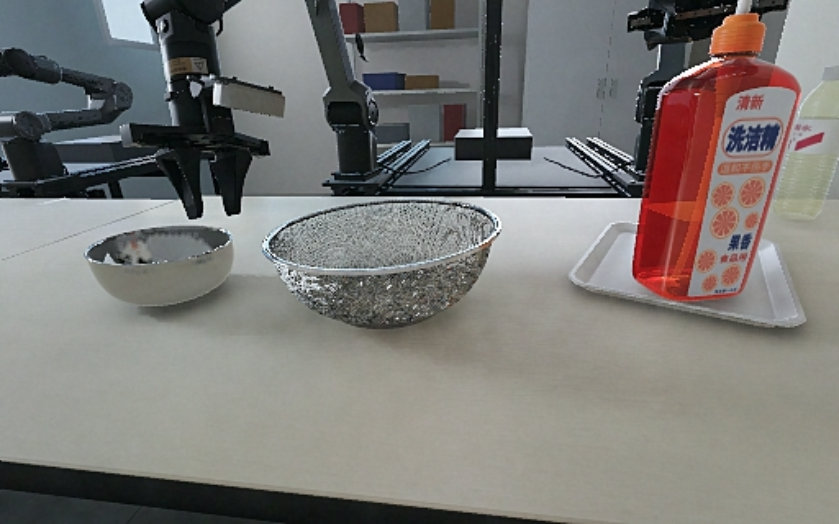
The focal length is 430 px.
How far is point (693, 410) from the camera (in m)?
0.273
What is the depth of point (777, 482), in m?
0.222
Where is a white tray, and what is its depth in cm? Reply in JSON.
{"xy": [762, 293], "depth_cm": 41.6}
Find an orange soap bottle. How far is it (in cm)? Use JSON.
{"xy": [715, 100], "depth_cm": 33.5}
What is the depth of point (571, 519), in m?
0.205
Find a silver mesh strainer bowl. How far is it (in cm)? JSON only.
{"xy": [490, 228], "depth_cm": 40.7}
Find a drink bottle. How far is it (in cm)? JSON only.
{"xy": [811, 182], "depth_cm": 62.5}
